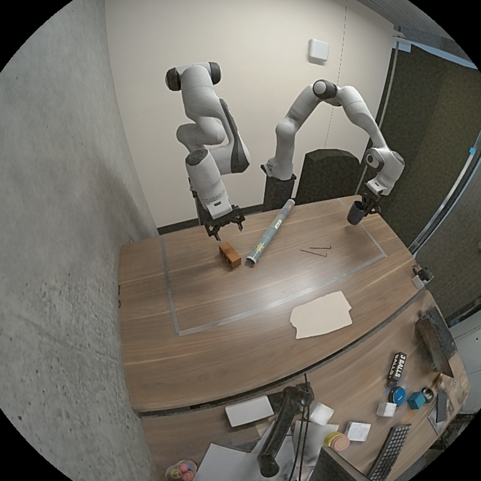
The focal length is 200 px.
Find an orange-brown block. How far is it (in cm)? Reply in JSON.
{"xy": [230, 252], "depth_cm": 79.9}
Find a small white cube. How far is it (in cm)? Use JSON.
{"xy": [389, 412], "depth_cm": 39.8}
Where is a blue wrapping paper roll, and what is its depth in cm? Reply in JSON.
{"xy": [253, 258], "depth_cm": 80.4}
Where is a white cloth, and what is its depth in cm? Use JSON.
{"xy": [325, 315], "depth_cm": 67.6}
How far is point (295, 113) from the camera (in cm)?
88.9
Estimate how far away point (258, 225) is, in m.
0.975
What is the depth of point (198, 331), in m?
0.642
